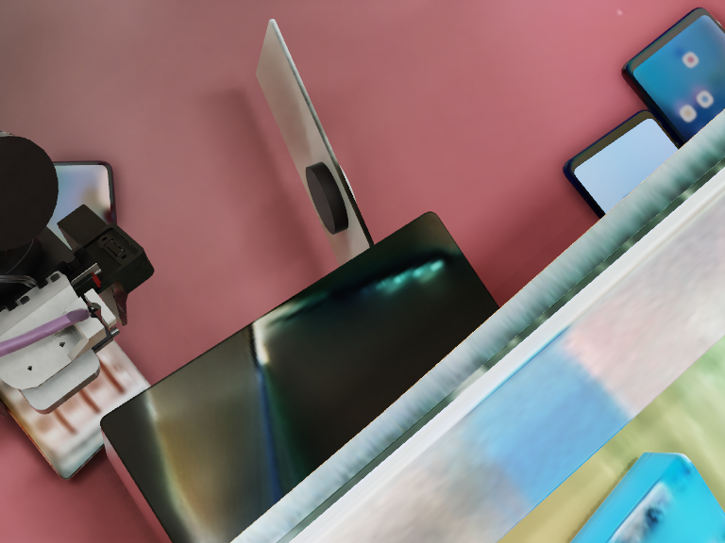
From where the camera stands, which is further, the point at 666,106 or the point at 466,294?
the point at 666,106

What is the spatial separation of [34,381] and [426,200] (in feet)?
1.11

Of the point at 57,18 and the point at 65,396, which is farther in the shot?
the point at 57,18

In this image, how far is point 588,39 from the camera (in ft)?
3.73

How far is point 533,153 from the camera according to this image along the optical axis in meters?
1.12

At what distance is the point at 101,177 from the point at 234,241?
0.09 m

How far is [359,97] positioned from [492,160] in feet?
0.32

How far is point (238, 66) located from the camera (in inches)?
43.33

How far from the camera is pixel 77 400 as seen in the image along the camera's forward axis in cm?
102.5

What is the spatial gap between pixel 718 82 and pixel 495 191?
172 millimetres

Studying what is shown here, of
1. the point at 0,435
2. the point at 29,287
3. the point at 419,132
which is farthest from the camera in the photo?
the point at 419,132

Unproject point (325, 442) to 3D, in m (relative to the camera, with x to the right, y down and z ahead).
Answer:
(-0.020, 0.092, 0.902)

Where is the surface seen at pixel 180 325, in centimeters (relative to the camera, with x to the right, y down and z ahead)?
(-11.5, 3.4, 106.3)

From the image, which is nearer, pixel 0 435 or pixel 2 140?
pixel 2 140

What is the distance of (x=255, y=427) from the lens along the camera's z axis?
899 millimetres

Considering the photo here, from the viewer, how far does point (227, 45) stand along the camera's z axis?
110.2cm

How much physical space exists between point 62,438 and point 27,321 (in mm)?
180

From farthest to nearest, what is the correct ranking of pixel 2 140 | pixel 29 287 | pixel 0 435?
1. pixel 0 435
2. pixel 29 287
3. pixel 2 140

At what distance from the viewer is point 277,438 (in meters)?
0.90

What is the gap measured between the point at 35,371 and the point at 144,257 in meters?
0.10

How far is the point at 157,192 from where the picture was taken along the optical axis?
107.7cm

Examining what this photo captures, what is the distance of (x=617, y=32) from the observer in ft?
3.74

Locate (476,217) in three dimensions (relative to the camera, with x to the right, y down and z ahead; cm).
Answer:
(7.4, -3.6, 110.2)
